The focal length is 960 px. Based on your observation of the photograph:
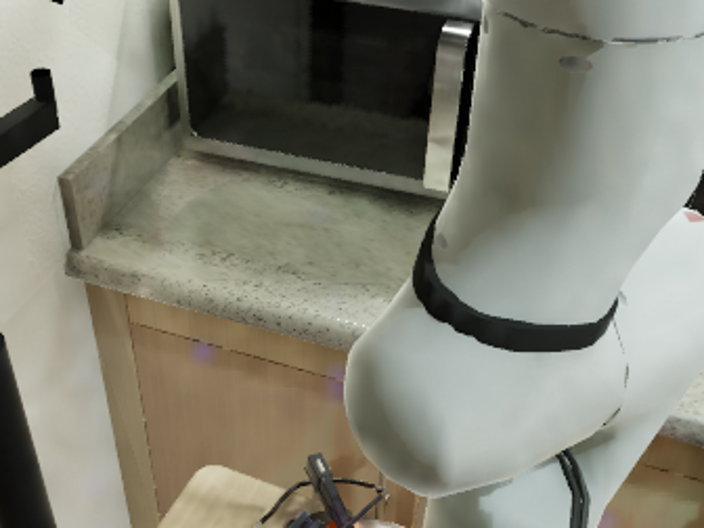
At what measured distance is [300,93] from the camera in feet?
3.974

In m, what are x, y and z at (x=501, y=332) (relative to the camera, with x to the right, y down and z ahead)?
(0.070, 0.033, 0.458)

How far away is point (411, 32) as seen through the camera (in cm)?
112.3

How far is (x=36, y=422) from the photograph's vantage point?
1.178m

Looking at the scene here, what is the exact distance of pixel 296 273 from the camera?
1147mm

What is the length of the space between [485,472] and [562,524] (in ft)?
0.414

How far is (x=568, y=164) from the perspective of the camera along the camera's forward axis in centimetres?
43.1

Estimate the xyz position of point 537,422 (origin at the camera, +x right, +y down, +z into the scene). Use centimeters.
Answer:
(9.1, 7.9, 47.7)

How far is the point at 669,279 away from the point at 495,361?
0.126 metres

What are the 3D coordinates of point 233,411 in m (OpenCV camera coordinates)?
(-0.159, 0.199, 1.267)

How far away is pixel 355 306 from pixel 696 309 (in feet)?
1.958

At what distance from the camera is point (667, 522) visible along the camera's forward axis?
1.112m

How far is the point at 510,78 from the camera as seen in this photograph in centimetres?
43.3

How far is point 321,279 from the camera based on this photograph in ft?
3.737

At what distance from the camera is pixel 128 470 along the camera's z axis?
1433 mm
